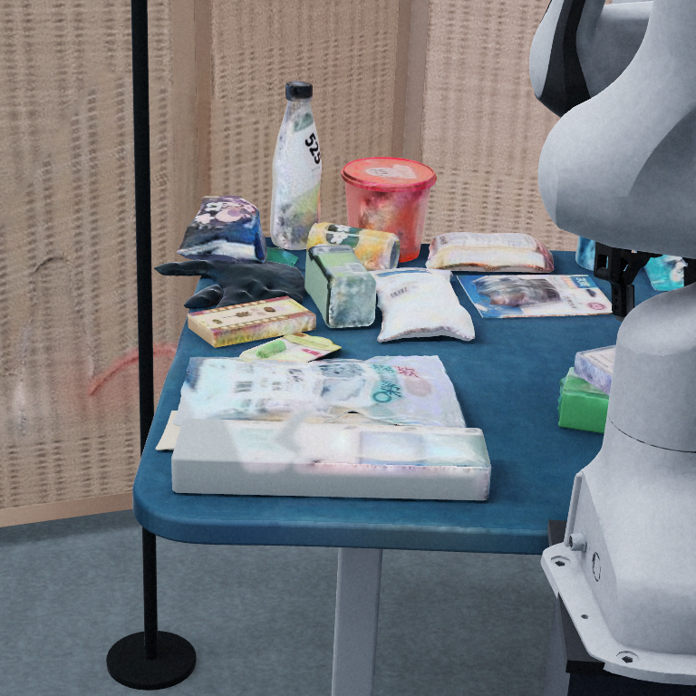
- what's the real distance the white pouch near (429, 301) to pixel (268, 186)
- 0.9 m
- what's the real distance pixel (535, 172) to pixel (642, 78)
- 1.7 m
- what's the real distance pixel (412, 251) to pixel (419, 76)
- 0.9 m
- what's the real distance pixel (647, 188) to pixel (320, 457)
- 0.4 m
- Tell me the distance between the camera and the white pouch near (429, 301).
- 1.6 m
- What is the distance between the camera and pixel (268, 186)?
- 2.5 m
